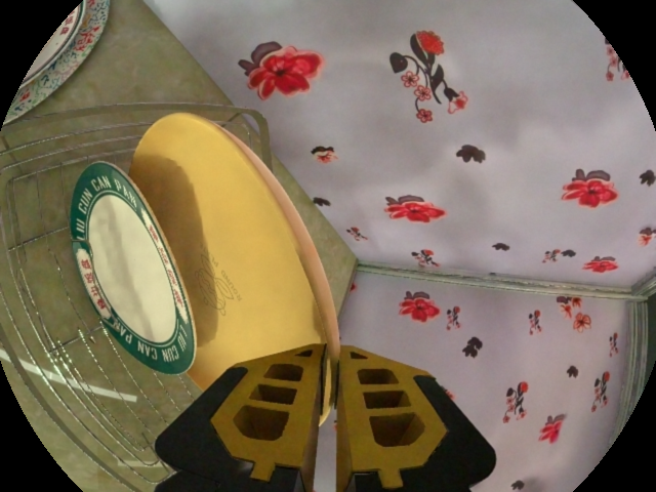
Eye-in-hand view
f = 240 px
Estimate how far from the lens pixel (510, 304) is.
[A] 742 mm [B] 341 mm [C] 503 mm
C
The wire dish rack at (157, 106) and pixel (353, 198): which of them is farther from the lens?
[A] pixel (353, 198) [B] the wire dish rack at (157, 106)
A
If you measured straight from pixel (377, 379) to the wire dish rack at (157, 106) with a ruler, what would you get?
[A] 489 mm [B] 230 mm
B
